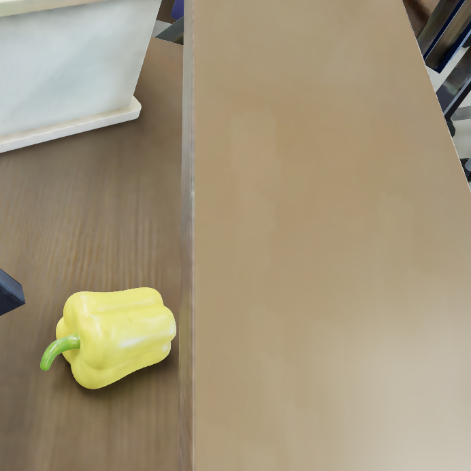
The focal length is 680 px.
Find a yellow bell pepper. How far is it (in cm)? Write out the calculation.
Position in the image: (140, 336)
Edges: (52, 342), (175, 334)
Apparent span = √((175 − 52)² + (342 − 334)²) = 123 px
Real span ≈ 6.5 cm
Depth = focal length × real span ÷ apparent span = 680 × 6.5 ÷ 123 = 35.9 cm
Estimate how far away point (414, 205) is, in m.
0.32
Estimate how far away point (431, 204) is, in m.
0.33
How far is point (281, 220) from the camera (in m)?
0.29
